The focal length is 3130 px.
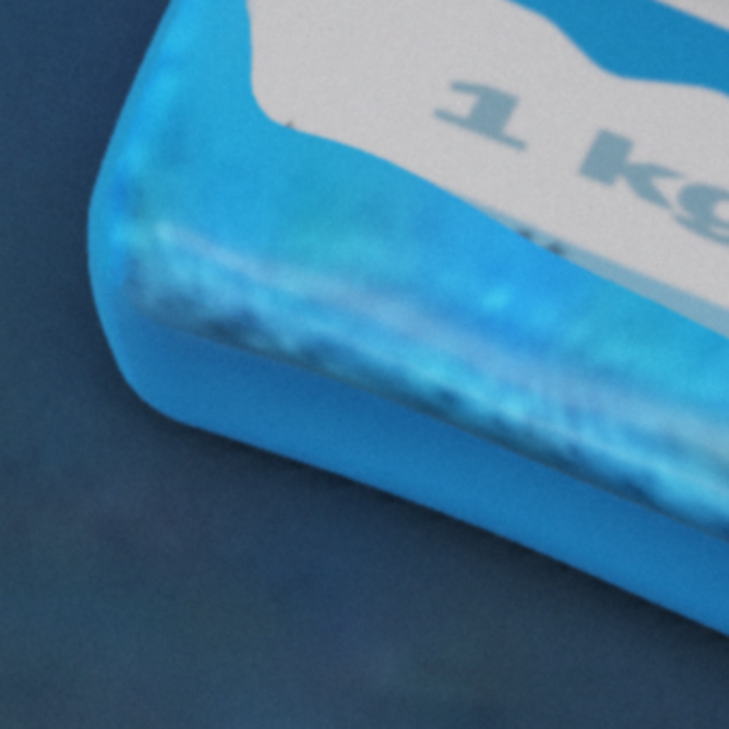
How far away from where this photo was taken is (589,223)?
35.9 centimetres

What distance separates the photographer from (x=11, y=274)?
448 mm

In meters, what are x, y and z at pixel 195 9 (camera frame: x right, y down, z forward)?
(-0.021, -0.043, 0.383)

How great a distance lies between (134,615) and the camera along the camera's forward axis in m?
0.429

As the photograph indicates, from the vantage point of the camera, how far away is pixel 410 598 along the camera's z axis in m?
0.425

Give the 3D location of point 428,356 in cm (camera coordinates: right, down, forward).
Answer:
(0.7, -0.1, 35.9)

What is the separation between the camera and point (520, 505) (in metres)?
0.407

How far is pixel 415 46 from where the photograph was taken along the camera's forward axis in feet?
1.207

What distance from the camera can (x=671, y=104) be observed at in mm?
362

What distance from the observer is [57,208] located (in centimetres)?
45.0

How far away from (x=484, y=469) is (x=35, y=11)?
0.107 m

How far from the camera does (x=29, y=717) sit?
42.6 cm

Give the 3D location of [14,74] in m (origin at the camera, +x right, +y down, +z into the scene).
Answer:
(-0.051, -0.043, 0.458)

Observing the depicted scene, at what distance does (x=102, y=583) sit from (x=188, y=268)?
0.076 m
